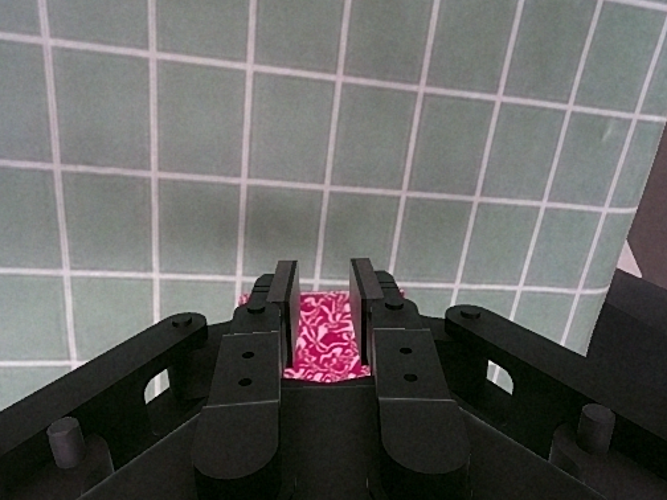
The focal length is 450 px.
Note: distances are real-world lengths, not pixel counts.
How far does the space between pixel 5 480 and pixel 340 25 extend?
0.19m

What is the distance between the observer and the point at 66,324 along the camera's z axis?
20.6 cm

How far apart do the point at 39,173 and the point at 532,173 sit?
0.751ft

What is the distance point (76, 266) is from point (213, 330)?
0.12 meters

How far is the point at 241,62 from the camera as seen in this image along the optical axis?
0.615ft

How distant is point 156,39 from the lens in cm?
17.8

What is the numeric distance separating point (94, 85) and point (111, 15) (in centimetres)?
2.7

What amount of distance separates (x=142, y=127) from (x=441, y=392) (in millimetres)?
167

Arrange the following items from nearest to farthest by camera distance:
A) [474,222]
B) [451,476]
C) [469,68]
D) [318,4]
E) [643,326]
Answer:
1. [451,476]
2. [318,4]
3. [469,68]
4. [474,222]
5. [643,326]

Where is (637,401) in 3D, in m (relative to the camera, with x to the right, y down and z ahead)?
(0.054, 0.027, 0.080)

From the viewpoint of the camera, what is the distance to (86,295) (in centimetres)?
20.4

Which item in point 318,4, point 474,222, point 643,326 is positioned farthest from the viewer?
point 643,326

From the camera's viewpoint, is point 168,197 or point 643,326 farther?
point 643,326

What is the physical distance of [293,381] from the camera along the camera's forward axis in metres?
0.09

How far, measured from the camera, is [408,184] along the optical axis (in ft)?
0.72

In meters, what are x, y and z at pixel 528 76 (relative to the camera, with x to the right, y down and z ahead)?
(0.091, -0.081, 0.215)

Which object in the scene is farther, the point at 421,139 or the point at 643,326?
the point at 643,326

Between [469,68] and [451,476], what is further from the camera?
[469,68]

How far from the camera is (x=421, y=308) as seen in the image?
0.797 ft

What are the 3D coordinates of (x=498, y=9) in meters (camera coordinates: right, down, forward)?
(0.072, -0.105, 0.203)

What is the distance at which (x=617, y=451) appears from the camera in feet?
0.26

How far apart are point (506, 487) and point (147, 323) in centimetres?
18.9

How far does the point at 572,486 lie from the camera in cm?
6.4
